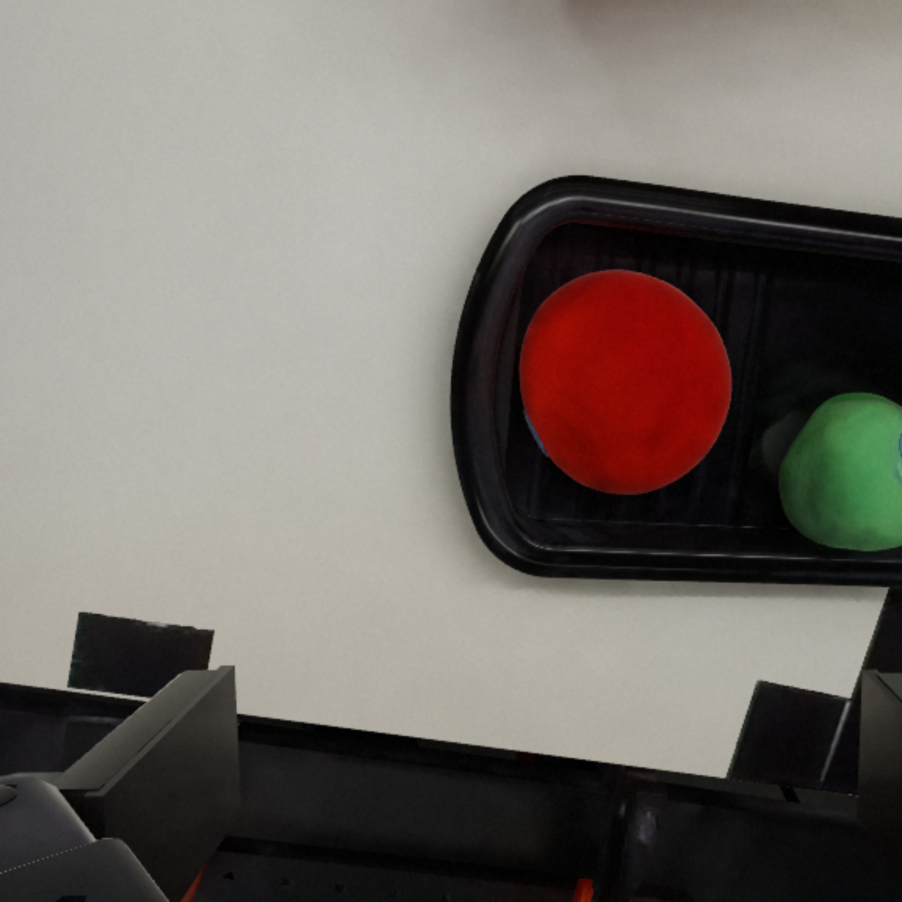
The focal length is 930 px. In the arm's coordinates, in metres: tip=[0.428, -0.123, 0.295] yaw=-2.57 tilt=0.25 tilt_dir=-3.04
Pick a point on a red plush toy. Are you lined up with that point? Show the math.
Red plush toy: at (600, 393)
Spot straight below the gripper: (423, 424)
Error right in the image ≈ 0.054 m
Error up in the image ≈ 0.021 m
Image right, in the arm's axes = (cos(yaw), sin(yaw)) = (cos(-2.57), sin(-2.57)) = (-0.841, -0.541)
Image up, in the arm's axes = (-sin(yaw), cos(yaw)) = (0.541, -0.841)
Move = error right × image right + error up × image up = 0.054 × (-0.841, -0.541) + 0.021 × (0.541, -0.841) = (-0.034, -0.047) m
Goal = tip + move = (0.428, -0.123) + (-0.034, -0.047) = (0.394, -0.170) m
Distance to move = √((-0.034)² + (-0.047)²) = 0.058 m
Lined up (within 0.02 m)? 0.058 ≥ 0.02, so no
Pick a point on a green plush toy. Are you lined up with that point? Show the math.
Green plush toy: at (847, 495)
Spot straight below the gripper: (423, 424)
Error right in the image ≈ 0.155 m
Error up in the image ≈ -0.023 m
Image right, in the arm's axes = (cos(yaw), sin(yaw)) = (cos(-2.57), sin(-2.57)) = (-0.841, -0.541)
Image up, in the arm's axes = (-sin(yaw), cos(yaw)) = (0.541, -0.841)
Move = error right × image right + error up × image up = 0.155 × (-0.841, -0.541) + (-0.023) × (0.541, -0.841) = (-0.143, -0.065) m
Goal = tip + move = (0.428, -0.123) + (-0.143, -0.065) = (0.285, -0.188) m
Distance to move = √((-0.143)² + (-0.065)²) = 0.157 m
Lined up (within 0.02 m)? 0.157 ≥ 0.02, so no
